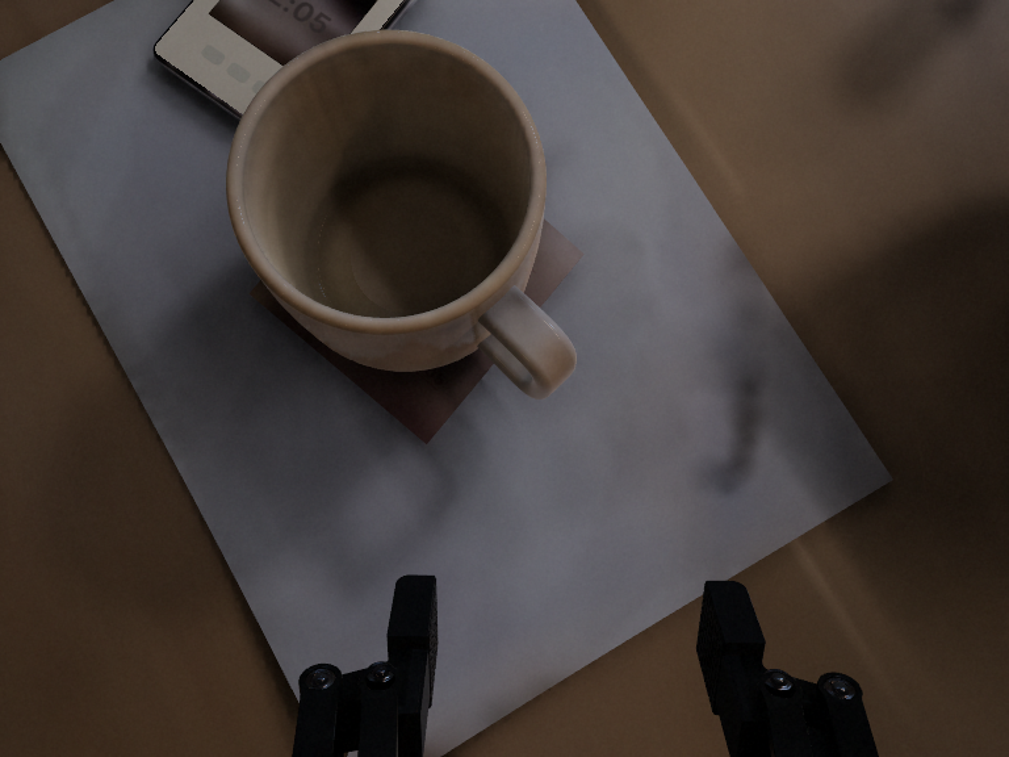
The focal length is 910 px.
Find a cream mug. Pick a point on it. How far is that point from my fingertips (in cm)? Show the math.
Where the fingertips would meet: pixel (569, 625), depth ≈ 18.3 cm
Cream mug: pixel (442, 178), depth ≈ 32.0 cm
Ahead = object depth - fingertip depth = 32.0 - 18.3 = 13.7 cm
Right of the fingertips ≈ -3.5 cm
Down from the fingertips ≈ -12.0 cm
Total distance = sqrt(ahead^2 + right^2 + down^2) = sqrt(13.7^2 + (-3.5)^2 + (-12.0)^2) = 18.5 cm
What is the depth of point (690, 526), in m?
0.310
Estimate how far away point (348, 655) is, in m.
0.297
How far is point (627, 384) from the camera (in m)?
0.317
